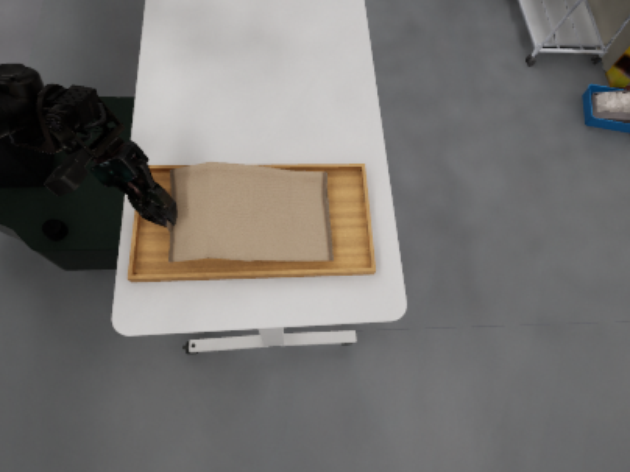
lens-to-brown towel seen at (x=212, y=221) distance = 0.87 m
the surface at (x=527, y=313) vs the wooden tray wall seen at (x=284, y=274) farther = The surface at (x=527, y=313)
camera depth of the surface at (x=242, y=53) = 1.14 m
closest to lens, the surface at (x=375, y=404) or the surface at (x=401, y=240) = The surface at (x=375, y=404)
depth at the surface at (x=532, y=122) = 2.13 m
